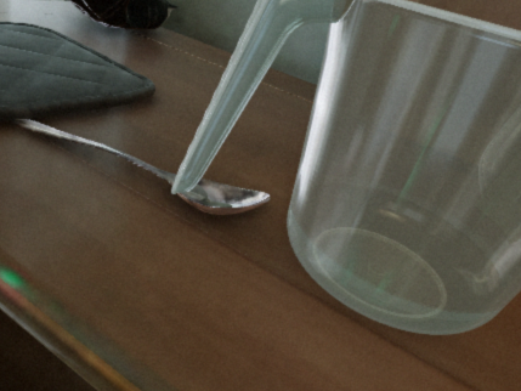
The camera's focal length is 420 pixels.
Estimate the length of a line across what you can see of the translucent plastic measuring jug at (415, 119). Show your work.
Actual size ≈ 11.2 cm
Edges: (362, 314), (446, 11)
Apparent size = √((446 - 362)² + (314 - 11)²) = 314 px
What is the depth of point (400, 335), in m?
0.185
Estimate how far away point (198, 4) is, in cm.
63.1
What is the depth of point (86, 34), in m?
0.514
